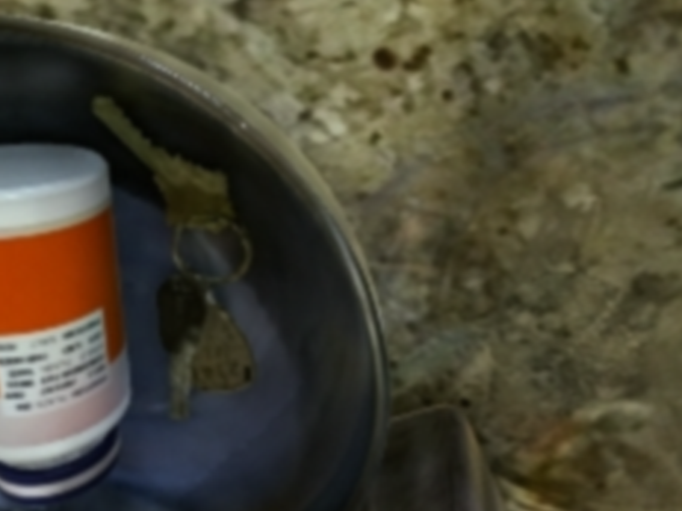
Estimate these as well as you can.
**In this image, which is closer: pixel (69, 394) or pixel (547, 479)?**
pixel (69, 394)

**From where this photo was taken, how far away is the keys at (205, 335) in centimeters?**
22.1

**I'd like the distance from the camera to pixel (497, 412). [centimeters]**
23.5

